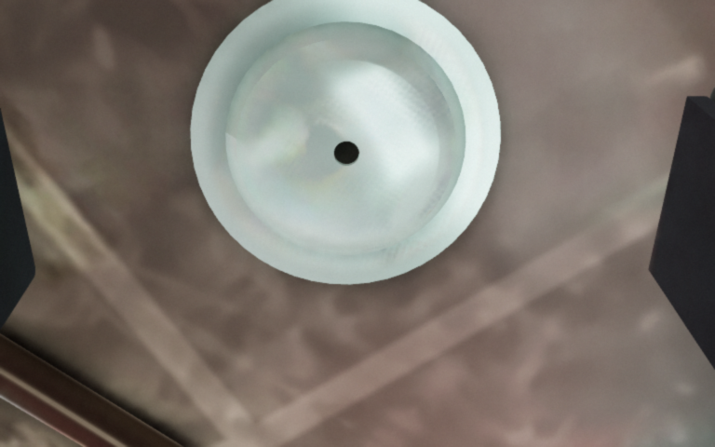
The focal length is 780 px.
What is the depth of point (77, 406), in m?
0.137
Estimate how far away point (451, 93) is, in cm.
12.3
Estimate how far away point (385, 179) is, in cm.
12.3
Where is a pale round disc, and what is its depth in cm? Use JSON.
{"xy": [252, 156], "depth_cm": 12.2}
